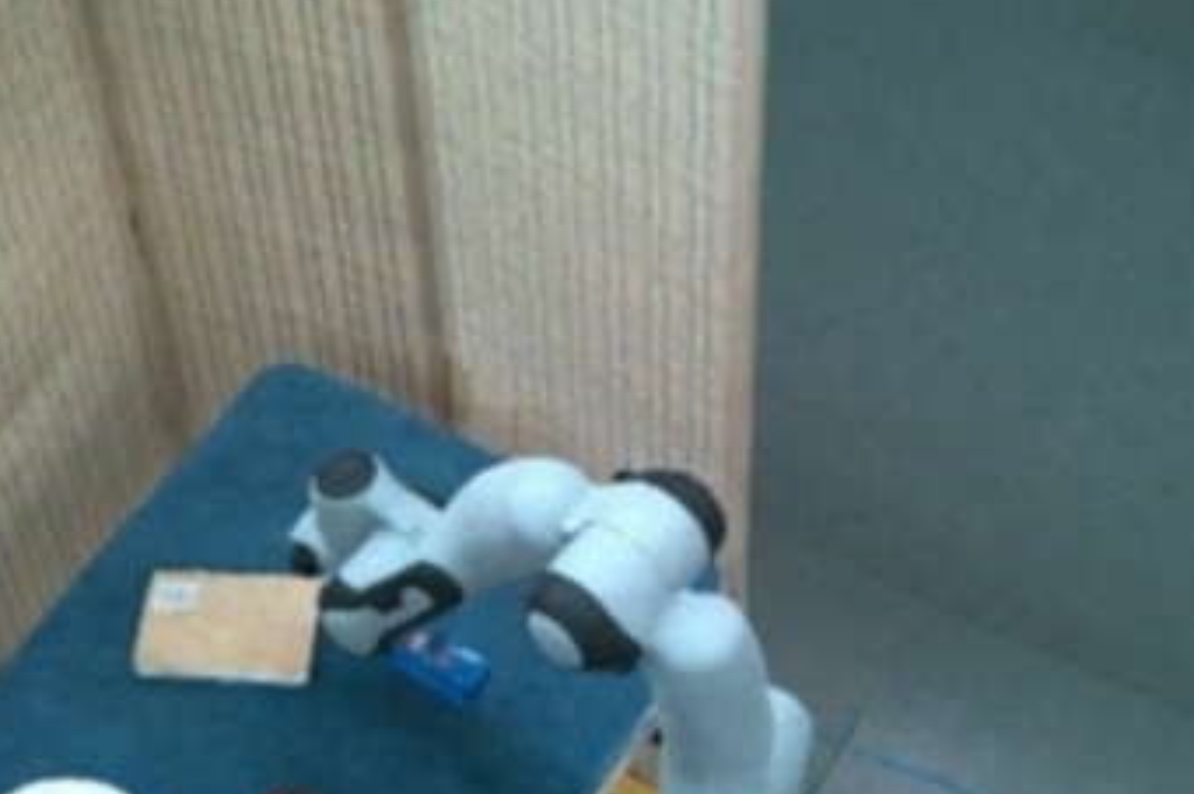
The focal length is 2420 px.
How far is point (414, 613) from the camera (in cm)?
241.1
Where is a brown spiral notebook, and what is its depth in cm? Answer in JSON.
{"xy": [190, 631], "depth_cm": 294.7}
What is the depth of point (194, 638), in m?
2.94
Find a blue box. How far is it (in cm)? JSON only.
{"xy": [449, 662], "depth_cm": 277.1}
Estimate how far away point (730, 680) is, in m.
2.23
